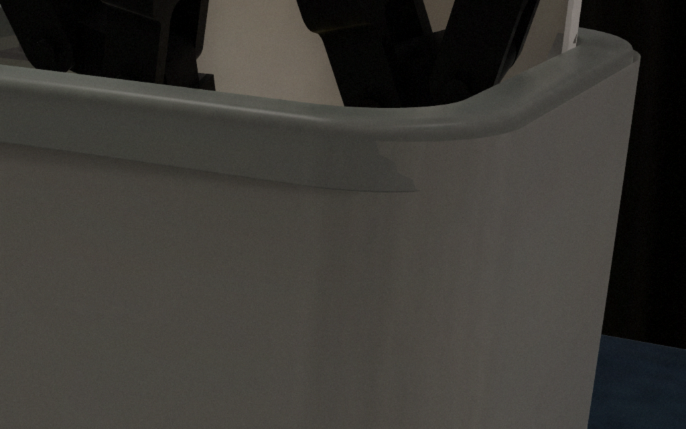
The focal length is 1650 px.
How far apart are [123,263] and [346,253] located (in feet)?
0.134

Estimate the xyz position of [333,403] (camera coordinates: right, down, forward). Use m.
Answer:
(-0.002, 0.031, 0.272)

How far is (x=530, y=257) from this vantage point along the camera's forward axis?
296 millimetres

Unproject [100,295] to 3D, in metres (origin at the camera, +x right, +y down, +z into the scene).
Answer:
(-0.042, 0.014, 0.283)

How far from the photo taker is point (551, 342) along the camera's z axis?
1.060 feet

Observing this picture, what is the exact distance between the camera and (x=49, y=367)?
11.46 inches

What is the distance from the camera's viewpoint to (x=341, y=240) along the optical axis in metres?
0.264

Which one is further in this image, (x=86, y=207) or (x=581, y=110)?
(x=581, y=110)

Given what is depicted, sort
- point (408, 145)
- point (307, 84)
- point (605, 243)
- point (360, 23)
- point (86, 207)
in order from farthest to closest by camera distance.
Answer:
point (307, 84) > point (605, 243) > point (360, 23) > point (86, 207) > point (408, 145)

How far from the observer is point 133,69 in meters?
0.340

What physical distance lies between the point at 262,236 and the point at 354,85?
63 mm

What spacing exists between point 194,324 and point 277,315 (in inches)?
0.62

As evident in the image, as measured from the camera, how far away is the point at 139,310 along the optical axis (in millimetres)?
281

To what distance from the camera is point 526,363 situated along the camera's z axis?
12.11 inches

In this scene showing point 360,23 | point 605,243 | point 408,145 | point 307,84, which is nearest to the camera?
point 408,145

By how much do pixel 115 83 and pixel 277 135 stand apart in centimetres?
3.3

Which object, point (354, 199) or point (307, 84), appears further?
point (307, 84)

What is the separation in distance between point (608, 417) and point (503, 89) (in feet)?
1.095

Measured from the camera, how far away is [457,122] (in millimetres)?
263

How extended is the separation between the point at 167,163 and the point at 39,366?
0.048 metres

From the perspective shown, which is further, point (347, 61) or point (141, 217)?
point (347, 61)

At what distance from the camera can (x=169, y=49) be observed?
0.347 metres

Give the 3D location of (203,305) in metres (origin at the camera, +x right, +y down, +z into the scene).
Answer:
(-0.023, 0.015, 0.276)
